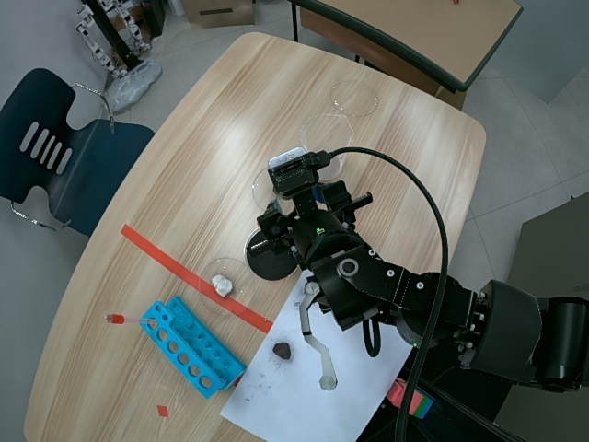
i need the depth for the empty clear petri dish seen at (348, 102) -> That's 20.1 inches.
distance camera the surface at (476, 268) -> The depth is 44.6 inches.
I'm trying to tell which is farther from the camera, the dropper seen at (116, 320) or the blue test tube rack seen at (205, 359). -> That would be the blue test tube rack.
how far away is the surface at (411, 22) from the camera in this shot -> 22.1 inches, roughly.
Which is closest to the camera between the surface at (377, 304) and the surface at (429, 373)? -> Closer: the surface at (377, 304)
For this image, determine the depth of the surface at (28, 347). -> Close to 26.0 inches.
